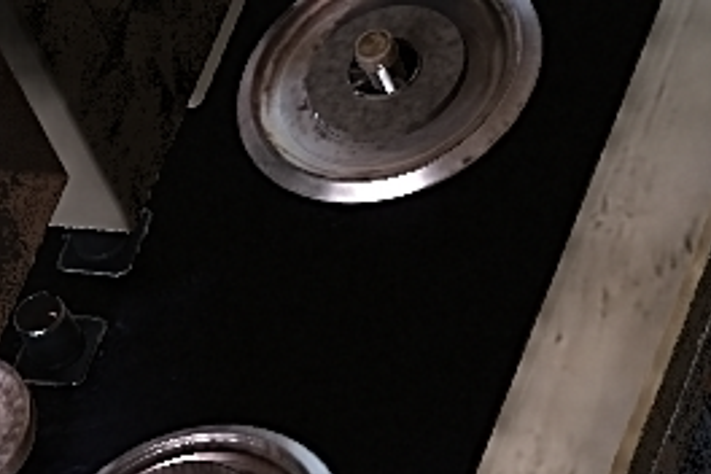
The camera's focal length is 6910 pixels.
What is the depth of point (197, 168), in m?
4.702
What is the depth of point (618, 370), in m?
4.475
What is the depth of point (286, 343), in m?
4.584
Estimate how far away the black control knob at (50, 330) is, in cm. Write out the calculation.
True size ≈ 5.5 cm
Edge pixels: (34, 293), (66, 368)
Apparent size = √((66 - 34)² + (368 - 293)²) = 82 px
Distance from the camera = focal length × true size / apparent size = 6910 × 5.5 / 82 = 463.5 cm
